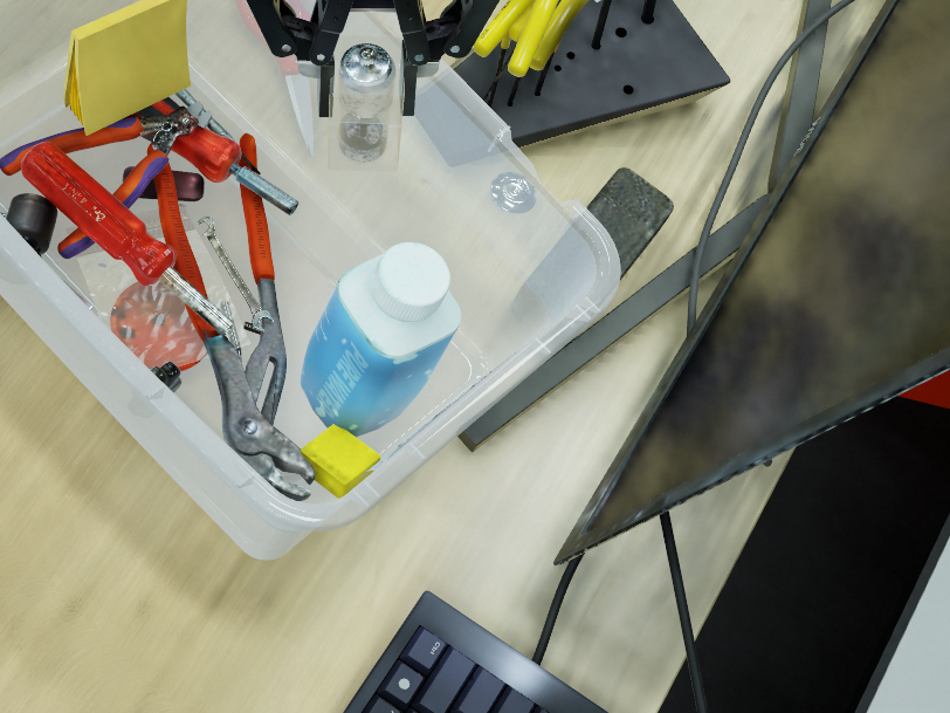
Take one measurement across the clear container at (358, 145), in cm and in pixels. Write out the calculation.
Actual span ≈ 4.0 cm
Edge pixels: (327, 143), (400, 148)
Apparent span = sqrt((400 - 327)^2 + (148 - 143)^2) = 73 px
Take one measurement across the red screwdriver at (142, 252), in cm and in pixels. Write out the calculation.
Actual span ≈ 15.6 cm
Edge pixels: (29, 151), (229, 330)
Apparent span = sqrt((229 - 29)^2 + (330 - 151)^2) = 268 px
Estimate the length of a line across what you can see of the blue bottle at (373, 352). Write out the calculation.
Actual span ≈ 7.2 cm
Edge pixels: (317, 323), (427, 380)
Apparent span = sqrt((427 - 317)^2 + (380 - 323)^2) = 124 px
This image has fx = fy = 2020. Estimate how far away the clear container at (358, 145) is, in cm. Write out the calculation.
Distance from the camera = focal length * actual span / apparent span = 2020 * 4.0 / 73 = 110.7 cm
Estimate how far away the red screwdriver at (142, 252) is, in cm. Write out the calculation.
Distance from the camera = focal length * actual span / apparent span = 2020 * 15.6 / 268 = 117.6 cm
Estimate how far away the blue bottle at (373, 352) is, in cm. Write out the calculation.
Distance from the camera = focal length * actual span / apparent span = 2020 * 7.2 / 124 = 117.3 cm
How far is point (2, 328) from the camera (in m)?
1.171
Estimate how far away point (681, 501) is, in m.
1.007
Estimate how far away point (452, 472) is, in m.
1.208
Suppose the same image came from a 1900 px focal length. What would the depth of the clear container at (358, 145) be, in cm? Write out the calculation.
Distance from the camera = focal length * actual span / apparent span = 1900 * 4.0 / 73 = 104.1 cm
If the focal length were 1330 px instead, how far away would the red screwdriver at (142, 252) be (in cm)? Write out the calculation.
Distance from the camera = focal length * actual span / apparent span = 1330 * 15.6 / 268 = 77.4 cm
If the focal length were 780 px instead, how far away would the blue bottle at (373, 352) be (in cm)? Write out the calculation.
Distance from the camera = focal length * actual span / apparent span = 780 * 7.2 / 124 = 45.3 cm
